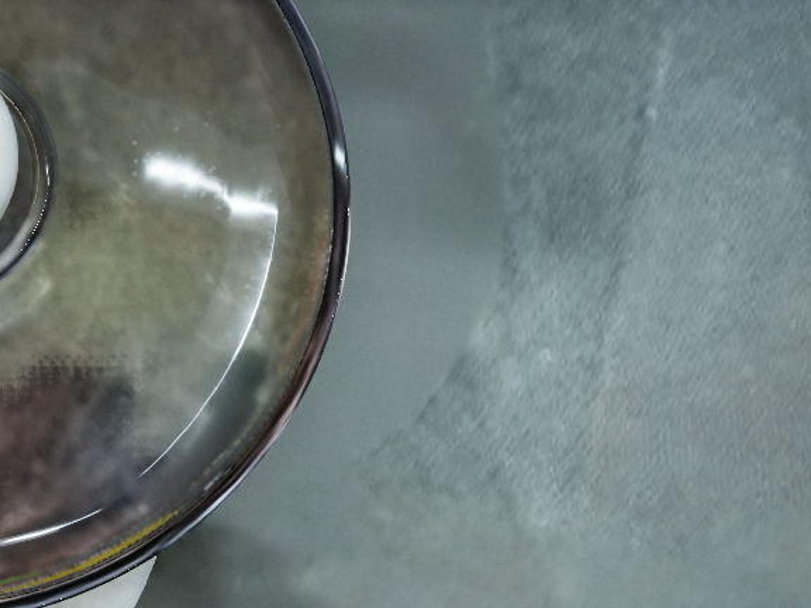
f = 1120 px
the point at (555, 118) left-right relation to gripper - right
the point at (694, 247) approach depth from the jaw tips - 12 centimetres
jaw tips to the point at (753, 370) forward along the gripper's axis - 10 centimetres
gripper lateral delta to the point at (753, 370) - right 9 centimetres
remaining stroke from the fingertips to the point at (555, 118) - 13 centimetres
